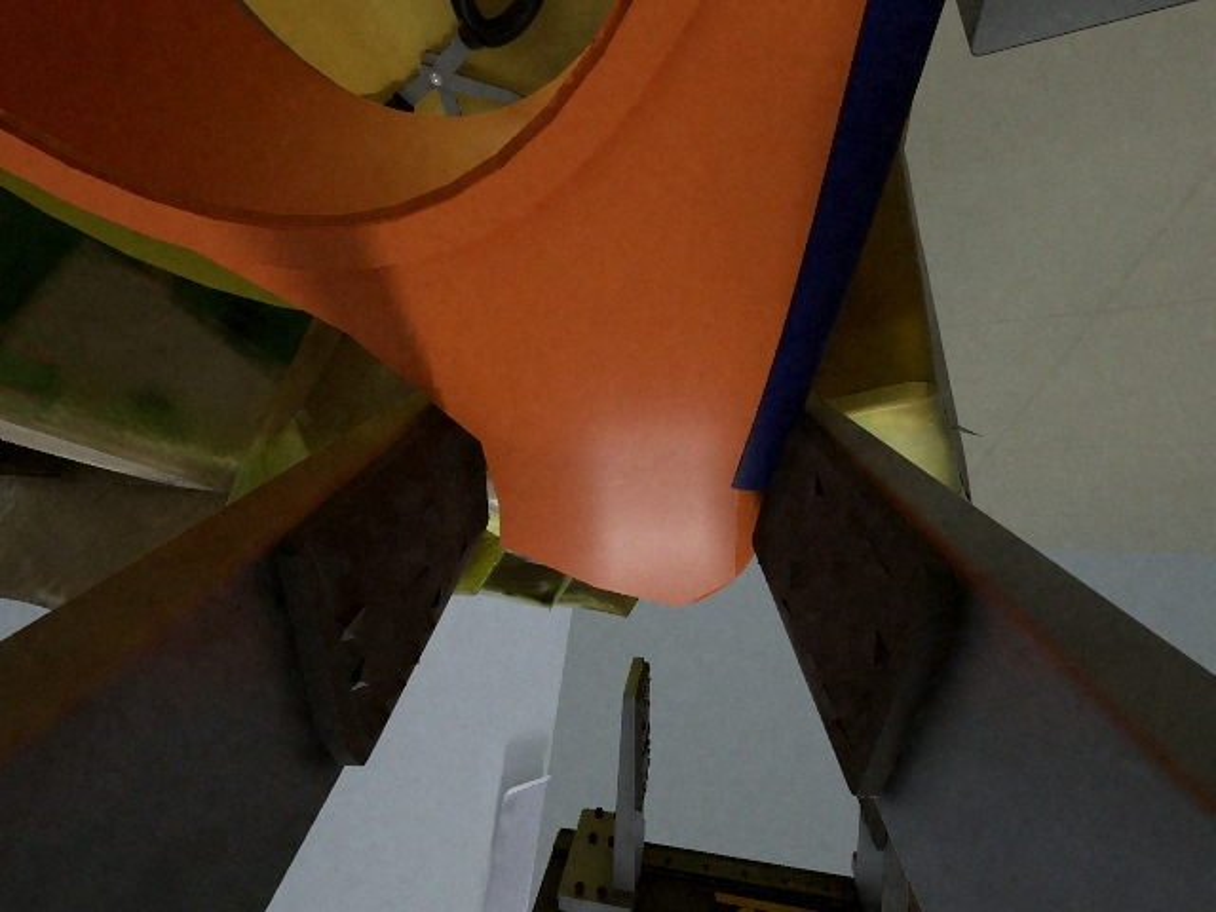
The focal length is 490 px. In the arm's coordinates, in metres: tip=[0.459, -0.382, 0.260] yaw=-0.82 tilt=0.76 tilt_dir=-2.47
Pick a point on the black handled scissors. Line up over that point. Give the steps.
Black handled scissors: at (496, 35)
Spot straight below the gripper: above the picture
Gap right in the picture ≈ -0.067 m
Gap up in the picture ≈ -0.038 m
Picture right, in the arm's axes = (cos(yaw), sin(yaw)) = (cos(-0.82), sin(-0.82)) = (0.682, -0.731)
Picture up, in the arm's axes = (-sin(yaw), cos(yaw)) = (0.731, 0.682)
Move = gap right × picture right + gap up × picture up = -0.067 × (0.682, -0.731) + (-0.038) × (0.731, 0.682) = (-0.073, 0.023) m
Target = tip + move = (0.459, -0.382) + (-0.073, 0.023) = (0.386, -0.359) m
Length of the move = √((-0.073)² + 0.023²) = 0.077 m
Lined up already (within 0.02 m)? 0.077 ≥ 0.02, so no
